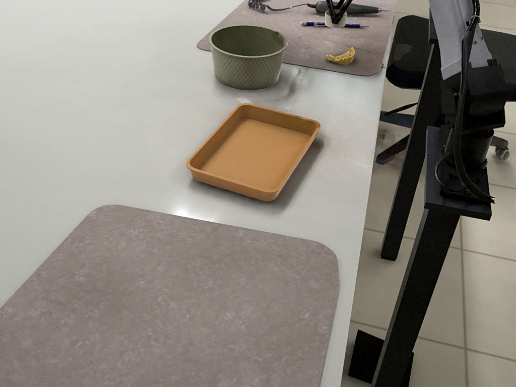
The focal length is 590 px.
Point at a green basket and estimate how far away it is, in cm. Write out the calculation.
Position in the image: (256, 67)
Edges: (212, 57), (283, 57)
Size in pixels = 283 - 212 = 71 px
Real size ≈ 13.4 cm
Depth = focal length * real size / size in pixels = 590 * 13.4 / 71 = 111.4 cm
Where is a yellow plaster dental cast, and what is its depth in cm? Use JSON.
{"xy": [341, 60], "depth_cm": 123.0}
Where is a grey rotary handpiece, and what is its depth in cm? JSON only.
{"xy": [369, 10], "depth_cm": 145.0}
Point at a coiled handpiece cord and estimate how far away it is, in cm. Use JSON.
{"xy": [262, 6], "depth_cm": 143.2}
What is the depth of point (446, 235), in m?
1.005
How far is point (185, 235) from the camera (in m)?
0.799
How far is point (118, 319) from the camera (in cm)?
68.1
